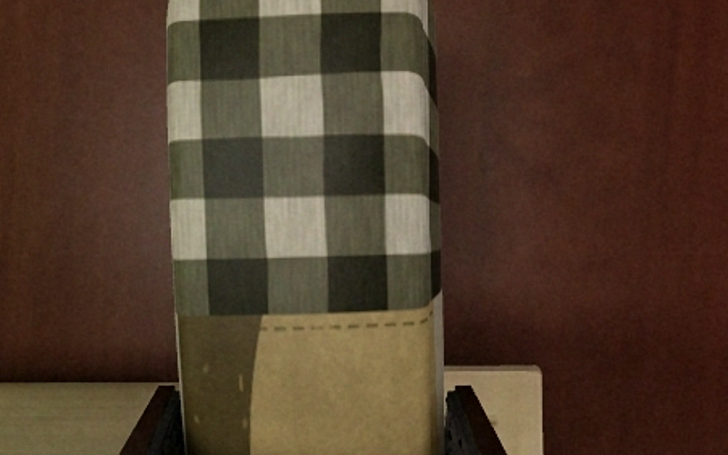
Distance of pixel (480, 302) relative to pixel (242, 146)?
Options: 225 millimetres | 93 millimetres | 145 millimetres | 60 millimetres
225 millimetres

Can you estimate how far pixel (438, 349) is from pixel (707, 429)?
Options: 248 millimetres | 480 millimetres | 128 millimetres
248 millimetres

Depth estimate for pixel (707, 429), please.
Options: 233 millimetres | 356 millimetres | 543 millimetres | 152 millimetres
356 millimetres

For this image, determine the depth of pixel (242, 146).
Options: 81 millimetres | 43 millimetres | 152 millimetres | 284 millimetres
152 millimetres

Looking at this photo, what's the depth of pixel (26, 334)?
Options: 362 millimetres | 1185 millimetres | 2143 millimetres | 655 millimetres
362 millimetres

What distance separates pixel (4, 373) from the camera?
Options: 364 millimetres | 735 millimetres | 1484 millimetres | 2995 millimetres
364 millimetres

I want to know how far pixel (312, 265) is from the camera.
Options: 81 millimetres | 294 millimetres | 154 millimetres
154 millimetres

